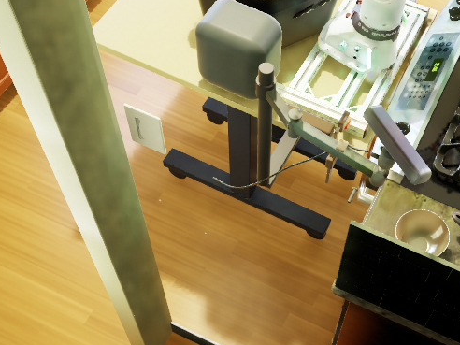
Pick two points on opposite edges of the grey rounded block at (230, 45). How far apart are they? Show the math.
Real size ~ 25.0 cm
Edge pixels: (195, 30), (280, 66)
Apparent size = sqrt((280 - 195)**2 + (66 - 30)**2) = 92 px
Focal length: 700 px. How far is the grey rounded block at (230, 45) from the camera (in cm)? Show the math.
Distance from the camera = focal length * real size / apparent size = 700 * 25.0 / 92 = 190.2 cm
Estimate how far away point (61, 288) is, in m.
2.441
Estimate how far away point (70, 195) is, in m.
1.422
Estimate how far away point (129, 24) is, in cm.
201.9
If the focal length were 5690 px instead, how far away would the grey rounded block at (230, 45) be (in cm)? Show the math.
Distance from the camera = focal length * real size / apparent size = 5690 * 25.0 / 92 = 1546.2 cm
